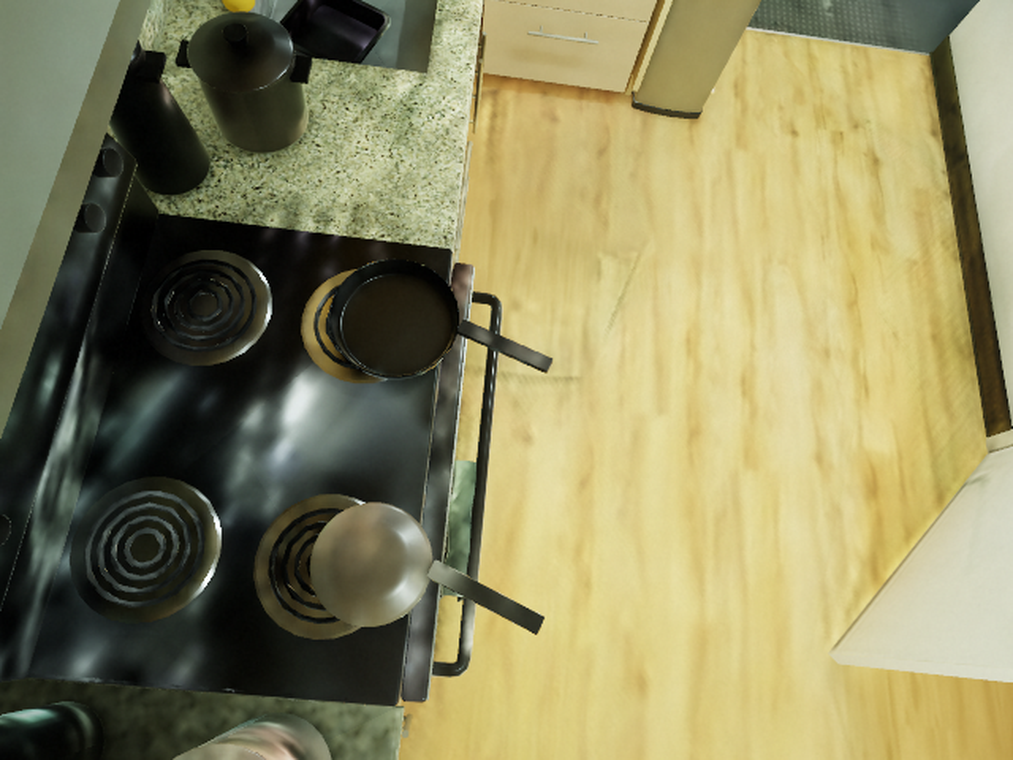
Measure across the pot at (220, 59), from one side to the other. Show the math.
Real span ≈ 17.7 cm
Edge pixels: (210, 108), (294, 53)
Span in the image = sqrt((294 - 210)^2 + (108 - 53)^2) = 100 px
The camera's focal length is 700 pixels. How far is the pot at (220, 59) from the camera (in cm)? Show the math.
Depth = focal length * real span / span in the image = 700 * 17.7 / 100 = 123.9 cm
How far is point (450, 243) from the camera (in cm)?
126.7
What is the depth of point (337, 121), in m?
1.328
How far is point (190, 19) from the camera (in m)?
1.371
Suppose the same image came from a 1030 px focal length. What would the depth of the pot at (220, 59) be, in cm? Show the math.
Depth = focal length * real span / span in the image = 1030 * 17.7 / 100 = 182.3 cm
